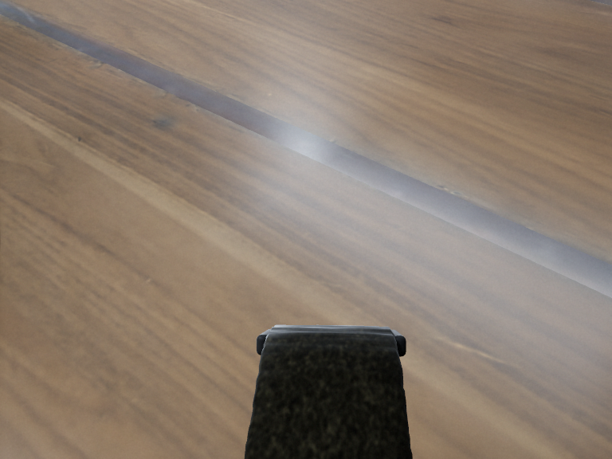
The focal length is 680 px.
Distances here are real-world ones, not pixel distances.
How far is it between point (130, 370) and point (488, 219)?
0.169 m

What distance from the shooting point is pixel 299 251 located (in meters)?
0.300

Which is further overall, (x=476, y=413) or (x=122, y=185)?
(x=122, y=185)

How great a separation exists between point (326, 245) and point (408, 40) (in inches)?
8.23

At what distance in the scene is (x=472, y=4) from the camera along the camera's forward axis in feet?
1.610

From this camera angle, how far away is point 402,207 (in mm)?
319

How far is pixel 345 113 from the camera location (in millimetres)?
386

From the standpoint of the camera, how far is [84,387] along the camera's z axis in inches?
9.83

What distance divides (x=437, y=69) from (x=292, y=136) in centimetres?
11.2

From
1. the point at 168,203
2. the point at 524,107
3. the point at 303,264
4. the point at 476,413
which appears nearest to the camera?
the point at 476,413

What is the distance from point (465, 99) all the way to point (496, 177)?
7.6 centimetres

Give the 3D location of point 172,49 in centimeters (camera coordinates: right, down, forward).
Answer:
(-9.1, -12.2, 46.0)

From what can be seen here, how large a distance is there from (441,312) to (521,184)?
0.095 metres

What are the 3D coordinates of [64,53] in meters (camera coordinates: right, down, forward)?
(-0.165, -0.120, 0.463)

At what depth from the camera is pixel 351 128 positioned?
1.225 feet

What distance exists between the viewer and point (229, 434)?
0.232 m

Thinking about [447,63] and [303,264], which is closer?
[303,264]

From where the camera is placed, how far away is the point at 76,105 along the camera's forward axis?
408mm

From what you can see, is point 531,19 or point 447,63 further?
point 531,19

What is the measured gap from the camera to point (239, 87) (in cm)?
41.5

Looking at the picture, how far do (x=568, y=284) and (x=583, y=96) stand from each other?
0.515ft

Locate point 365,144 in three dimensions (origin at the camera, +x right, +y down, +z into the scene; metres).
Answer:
(0.032, -0.045, 0.361)

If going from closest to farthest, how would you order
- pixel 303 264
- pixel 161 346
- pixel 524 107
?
pixel 161 346 → pixel 303 264 → pixel 524 107
